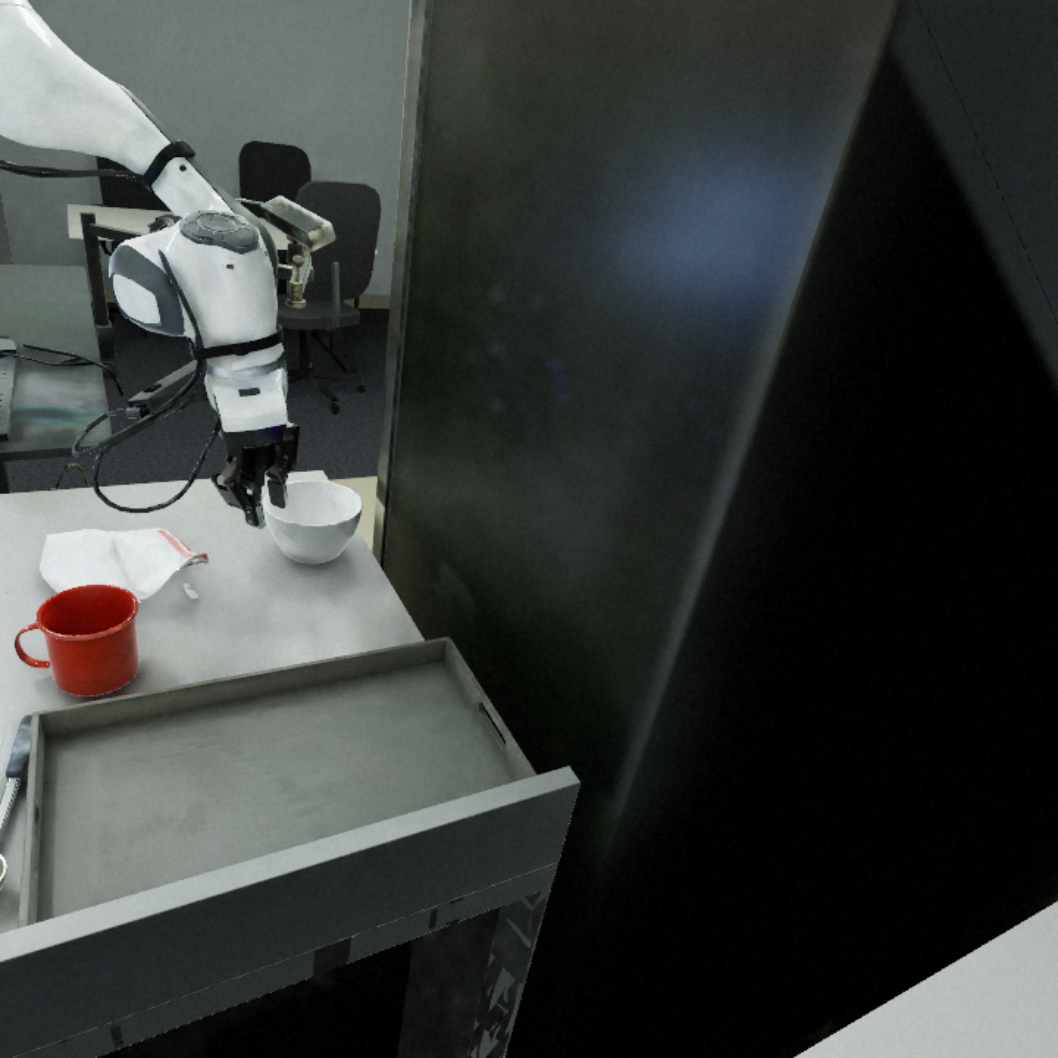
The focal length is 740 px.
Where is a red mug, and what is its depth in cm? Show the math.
Location: (75, 647)
Endpoints: (77, 586), (77, 695)
Size in the image = 695 - 586 = 109 px
Actual size ~ 11.0 cm
Depth = focal length * actual size / size in the image = 740 * 11.0 / 109 = 74.7 cm
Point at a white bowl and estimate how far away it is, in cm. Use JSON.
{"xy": [324, 504], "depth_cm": 106.3}
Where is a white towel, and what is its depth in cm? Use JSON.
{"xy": [137, 566], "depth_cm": 89.6}
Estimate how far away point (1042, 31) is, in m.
0.42
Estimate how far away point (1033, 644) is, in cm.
90.0
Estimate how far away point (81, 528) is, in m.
1.01
